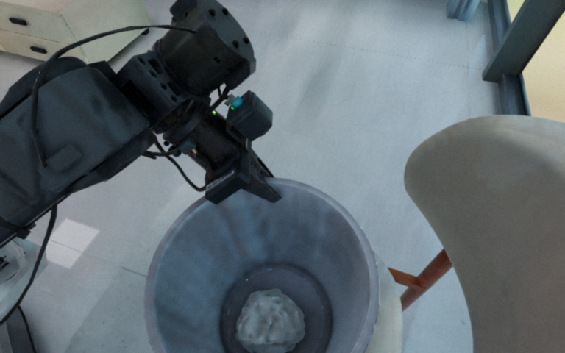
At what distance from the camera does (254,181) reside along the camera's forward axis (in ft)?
1.100

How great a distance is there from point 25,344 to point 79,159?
93.7 centimetres

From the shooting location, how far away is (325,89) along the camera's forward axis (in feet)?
5.253

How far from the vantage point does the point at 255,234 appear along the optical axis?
0.457 metres

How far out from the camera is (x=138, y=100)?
25.3cm

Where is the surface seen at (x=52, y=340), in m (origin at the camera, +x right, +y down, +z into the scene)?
(-0.679, 0.483, 0.897)

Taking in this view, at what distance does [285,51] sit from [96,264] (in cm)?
146.8

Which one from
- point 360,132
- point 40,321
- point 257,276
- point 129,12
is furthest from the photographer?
point 129,12

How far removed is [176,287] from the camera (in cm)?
34.6

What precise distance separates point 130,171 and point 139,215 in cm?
23.6

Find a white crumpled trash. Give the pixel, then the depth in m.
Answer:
(261,318), 0.415 m

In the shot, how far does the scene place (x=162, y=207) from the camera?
117.2 centimetres

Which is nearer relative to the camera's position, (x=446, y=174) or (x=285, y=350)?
(x=446, y=174)

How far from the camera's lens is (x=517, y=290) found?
282 mm

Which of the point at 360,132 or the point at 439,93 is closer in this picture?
the point at 360,132

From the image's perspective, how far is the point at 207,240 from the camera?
0.392m

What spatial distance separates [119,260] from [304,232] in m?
0.878

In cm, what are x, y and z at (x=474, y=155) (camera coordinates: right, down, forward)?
(21.0, -2.3, 33.4)
